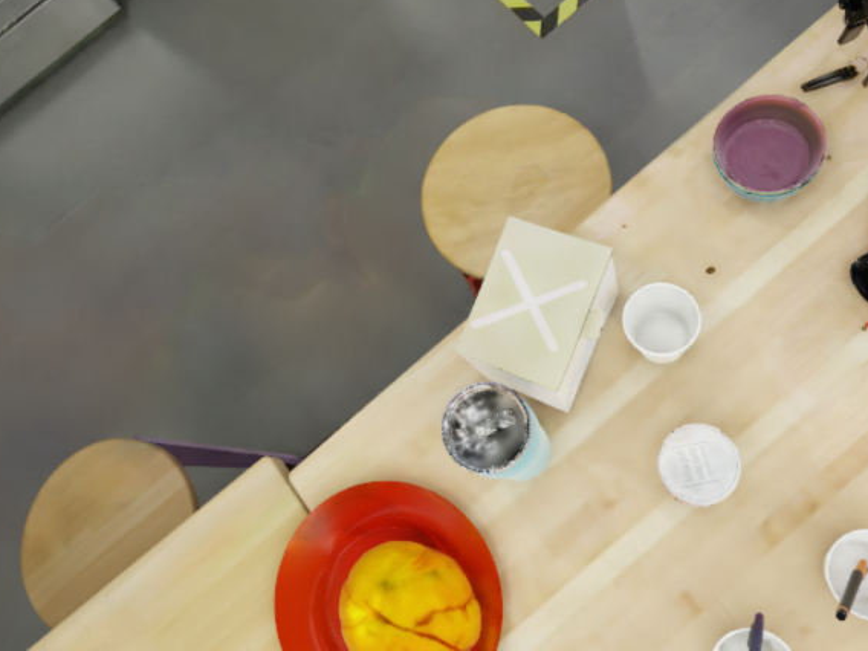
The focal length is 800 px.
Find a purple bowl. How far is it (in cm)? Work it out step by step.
Position in the image: (792, 141)
Edges: (770, 94), (770, 192)
Apparent size = 192 - 94 = 98 px
Physical size: about 11.1 cm
Distance from the camera = focal length * physical size / apparent size = 800 * 11.1 / 98 = 90.6 cm
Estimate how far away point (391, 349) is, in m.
2.044
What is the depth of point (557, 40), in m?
2.216
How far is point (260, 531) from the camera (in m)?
0.970
